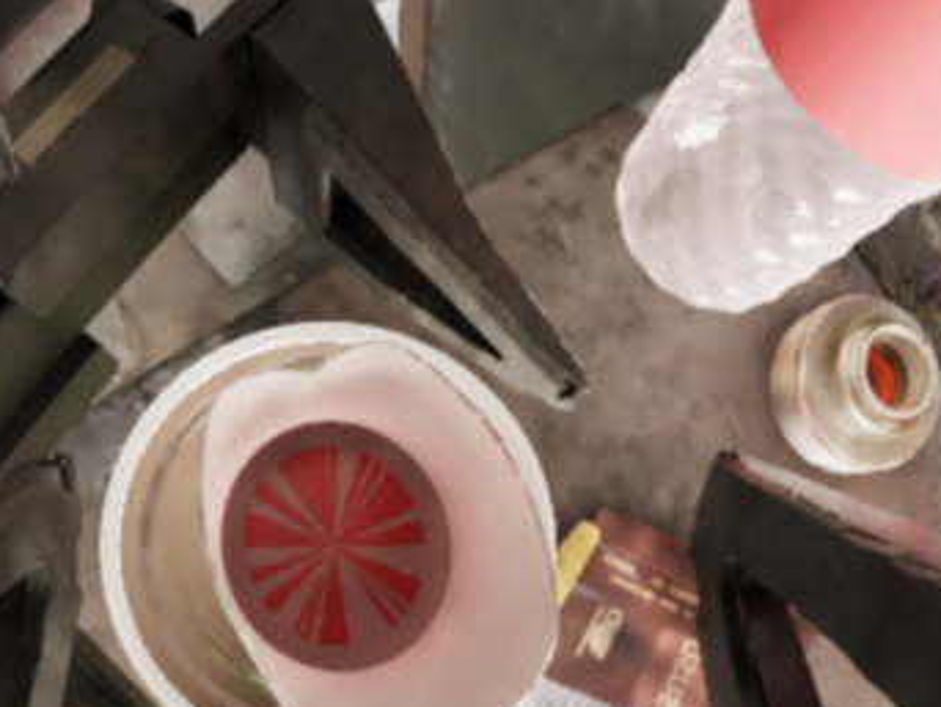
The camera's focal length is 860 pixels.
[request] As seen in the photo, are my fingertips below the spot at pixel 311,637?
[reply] No.
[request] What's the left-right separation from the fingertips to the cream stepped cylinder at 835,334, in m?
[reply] 0.13m right.
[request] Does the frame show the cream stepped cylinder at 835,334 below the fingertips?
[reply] No.
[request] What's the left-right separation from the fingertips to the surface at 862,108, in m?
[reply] 0.08m right.
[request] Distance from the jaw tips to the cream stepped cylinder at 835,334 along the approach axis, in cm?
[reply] Approx. 13cm.
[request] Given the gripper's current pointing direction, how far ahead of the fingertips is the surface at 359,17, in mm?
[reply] Approx. 58mm.
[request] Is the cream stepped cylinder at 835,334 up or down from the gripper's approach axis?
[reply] Down.
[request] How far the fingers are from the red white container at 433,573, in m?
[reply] Approx. 0.08m.
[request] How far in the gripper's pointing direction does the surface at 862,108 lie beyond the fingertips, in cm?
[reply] Approx. 5cm.
